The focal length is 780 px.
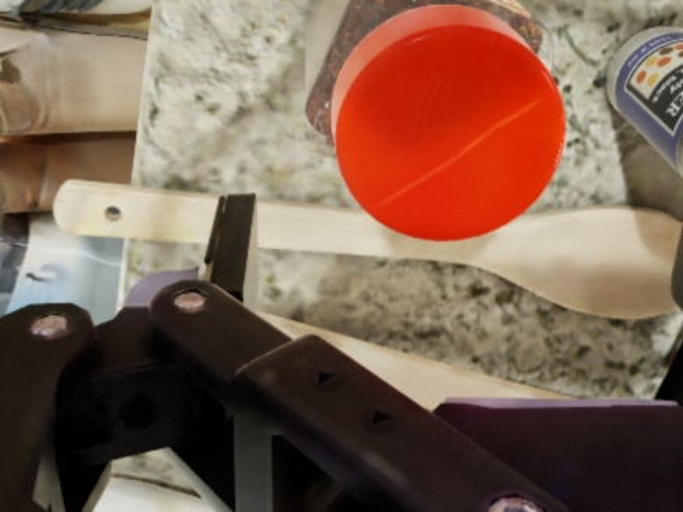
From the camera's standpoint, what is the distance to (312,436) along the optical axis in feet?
0.28

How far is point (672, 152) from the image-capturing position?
0.27m

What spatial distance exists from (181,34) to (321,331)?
0.491 ft

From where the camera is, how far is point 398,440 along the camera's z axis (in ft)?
0.28

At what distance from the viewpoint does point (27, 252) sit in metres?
0.66

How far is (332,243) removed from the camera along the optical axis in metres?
0.36

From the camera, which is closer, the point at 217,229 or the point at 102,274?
the point at 217,229

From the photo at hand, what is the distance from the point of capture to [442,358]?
0.41 metres

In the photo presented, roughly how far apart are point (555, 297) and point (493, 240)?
45mm

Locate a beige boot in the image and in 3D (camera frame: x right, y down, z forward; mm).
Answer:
[11,87], at (-305, -156, 711)

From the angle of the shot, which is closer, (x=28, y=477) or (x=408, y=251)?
(x=28, y=477)

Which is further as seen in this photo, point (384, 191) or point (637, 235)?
point (637, 235)

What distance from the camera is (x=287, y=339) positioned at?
10.5 cm

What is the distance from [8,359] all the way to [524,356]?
13.25 inches

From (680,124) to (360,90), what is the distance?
0.470 ft

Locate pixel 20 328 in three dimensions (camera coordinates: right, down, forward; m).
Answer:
(-0.043, 0.010, 0.106)

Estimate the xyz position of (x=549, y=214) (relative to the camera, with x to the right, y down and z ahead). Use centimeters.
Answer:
(9.5, -1.9, 35.8)

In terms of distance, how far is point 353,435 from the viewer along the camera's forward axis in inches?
3.32
